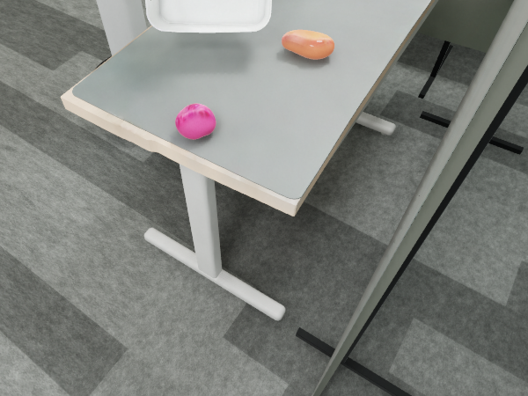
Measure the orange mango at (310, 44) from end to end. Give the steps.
Physical span ≈ 12.5 cm
Endpoints: (281, 38), (333, 49)
Span in the image = √((333 − 281)² + (49 − 38)²) = 53 px
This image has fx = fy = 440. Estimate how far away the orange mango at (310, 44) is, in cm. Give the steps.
Depth = focal length × physical span / span in the image = 440 × 12.5 / 53 = 103.8 cm
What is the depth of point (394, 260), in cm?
57.3
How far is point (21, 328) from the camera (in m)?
1.496
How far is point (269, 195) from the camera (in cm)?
83.7
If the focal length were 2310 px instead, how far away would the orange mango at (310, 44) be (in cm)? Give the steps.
Depth = focal length × physical span / span in the image = 2310 × 12.5 / 53 = 544.8 cm
